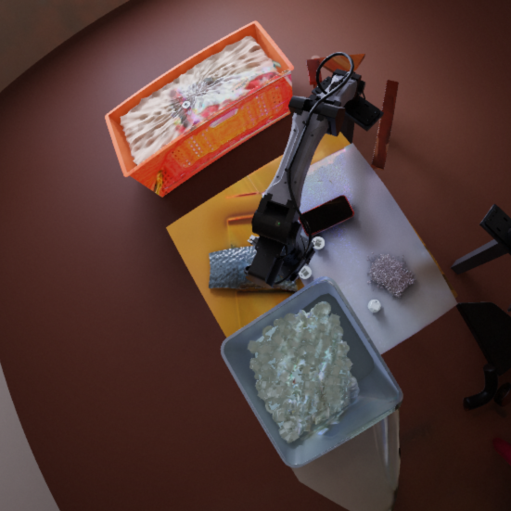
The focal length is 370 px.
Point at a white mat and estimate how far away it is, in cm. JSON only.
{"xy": [366, 236], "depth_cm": 91.3}
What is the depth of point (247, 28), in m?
1.31
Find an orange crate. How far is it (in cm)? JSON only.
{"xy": [247, 72], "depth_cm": 129.8}
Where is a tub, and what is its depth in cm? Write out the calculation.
Location: (282, 351)
Edges: (251, 408), (370, 337)
Span in the image = √((370 - 251)² + (408 - 337)²) = 139 px
Real span ≈ 30.0 cm
Depth = focal length × real span / span in the image = 370 × 30.0 / 139 = 79.9 cm
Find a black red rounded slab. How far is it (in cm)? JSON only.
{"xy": [323, 218], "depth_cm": 92.2}
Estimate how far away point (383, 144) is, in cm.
115.1
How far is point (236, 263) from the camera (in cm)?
92.7
